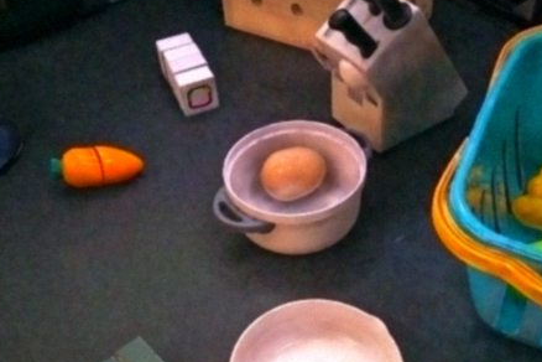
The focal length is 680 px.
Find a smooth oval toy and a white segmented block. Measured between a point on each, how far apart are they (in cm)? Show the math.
Smooth oval toy: pixel (290, 175), depth ≈ 56.8 cm
White segmented block: pixel (192, 82), depth ≈ 67.1 cm
Gap in the image plane ≈ 14.1 cm
Depth gap = 67.1 - 56.8 = 10.3 cm
Straight-line distance = √(gap in the image plane² + depth gap²) = √(14.1² + 10.3²) = 17.5 cm
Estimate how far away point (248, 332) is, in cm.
47.5
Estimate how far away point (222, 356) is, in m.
0.506
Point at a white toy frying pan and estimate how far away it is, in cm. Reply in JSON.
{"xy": [347, 358], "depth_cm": 48.9}
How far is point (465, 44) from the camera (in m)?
0.736
